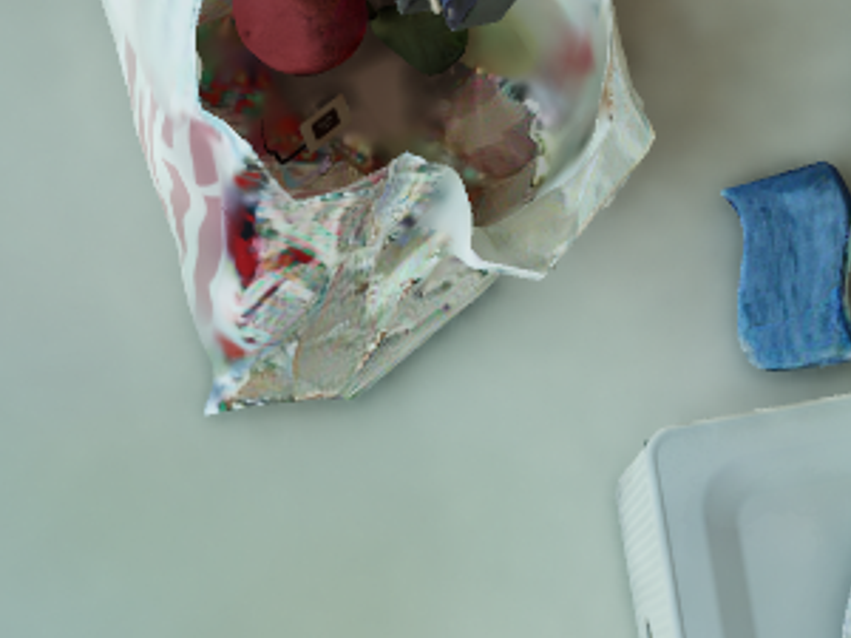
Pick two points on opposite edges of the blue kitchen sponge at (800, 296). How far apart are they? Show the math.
True size: about 11.6 cm
Edges: (785, 170), (809, 368)
Size in the image = sqrt((809 - 785)^2 + (368 - 170)^2) = 199 px
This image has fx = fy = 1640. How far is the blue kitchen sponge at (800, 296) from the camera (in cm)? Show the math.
Depth = focal length * true size / size in the image = 1640 * 11.6 / 199 = 95.6 cm
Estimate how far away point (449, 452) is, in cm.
94.5
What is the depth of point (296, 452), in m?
0.95
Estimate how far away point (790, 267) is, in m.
0.92
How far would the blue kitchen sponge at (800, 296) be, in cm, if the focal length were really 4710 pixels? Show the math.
Depth = focal length * true size / size in the image = 4710 * 11.6 / 199 = 274.6 cm
